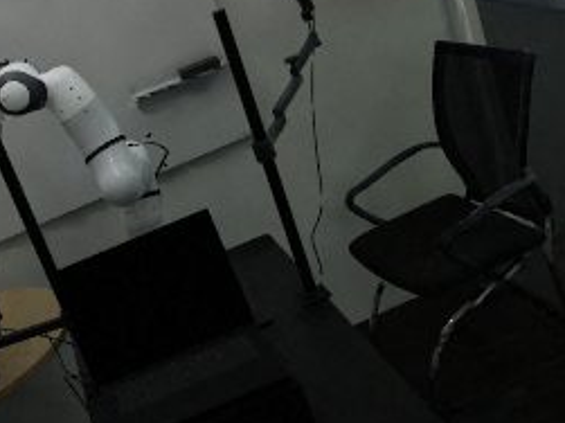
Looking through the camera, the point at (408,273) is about 293 cm away.
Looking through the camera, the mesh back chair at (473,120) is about 307 cm away.
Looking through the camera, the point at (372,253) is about 310 cm away.
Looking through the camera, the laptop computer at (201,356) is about 200 cm away.
